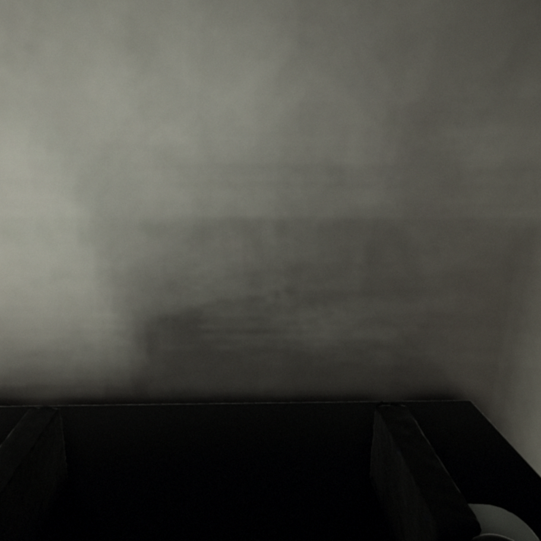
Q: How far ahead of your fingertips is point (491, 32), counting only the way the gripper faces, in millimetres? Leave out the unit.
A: 31
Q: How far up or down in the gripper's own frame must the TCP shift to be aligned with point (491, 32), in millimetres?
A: up: 112
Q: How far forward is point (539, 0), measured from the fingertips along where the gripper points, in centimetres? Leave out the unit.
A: 3.1
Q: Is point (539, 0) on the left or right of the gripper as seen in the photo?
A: right
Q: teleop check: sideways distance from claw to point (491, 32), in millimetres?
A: right: 82
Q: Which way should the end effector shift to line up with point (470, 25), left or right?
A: right
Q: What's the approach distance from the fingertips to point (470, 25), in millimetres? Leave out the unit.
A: 31
